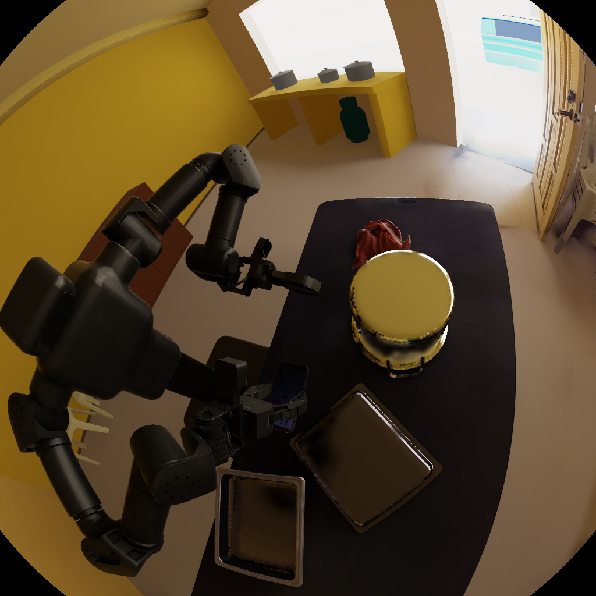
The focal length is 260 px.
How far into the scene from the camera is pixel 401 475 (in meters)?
0.449

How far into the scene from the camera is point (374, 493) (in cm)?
44.7

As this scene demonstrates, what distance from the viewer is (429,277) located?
1.770ft

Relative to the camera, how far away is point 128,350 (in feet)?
1.547

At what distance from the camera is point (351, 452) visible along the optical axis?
1.706 ft

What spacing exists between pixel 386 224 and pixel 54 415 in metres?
1.087

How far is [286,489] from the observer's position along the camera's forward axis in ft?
1.818

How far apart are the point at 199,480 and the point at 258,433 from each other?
160mm

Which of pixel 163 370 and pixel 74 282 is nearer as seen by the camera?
pixel 74 282

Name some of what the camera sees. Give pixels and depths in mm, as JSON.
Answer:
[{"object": "large cooking pot", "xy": [411, 321], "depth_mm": 502}, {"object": "metal pan", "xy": [340, 441], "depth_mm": 544}]

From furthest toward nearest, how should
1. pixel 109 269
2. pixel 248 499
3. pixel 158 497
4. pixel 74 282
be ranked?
pixel 248 499 > pixel 109 269 > pixel 74 282 > pixel 158 497

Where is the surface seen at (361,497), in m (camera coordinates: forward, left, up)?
(0.453, -0.142, -0.447)

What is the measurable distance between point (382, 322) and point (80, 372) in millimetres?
626

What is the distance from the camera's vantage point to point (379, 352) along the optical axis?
0.596 meters

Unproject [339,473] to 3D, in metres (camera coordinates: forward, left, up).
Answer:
(0.502, -0.095, -0.405)

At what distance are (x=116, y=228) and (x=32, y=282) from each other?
220 mm

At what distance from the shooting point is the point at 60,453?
0.285 metres

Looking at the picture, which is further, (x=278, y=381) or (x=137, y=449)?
(x=278, y=381)
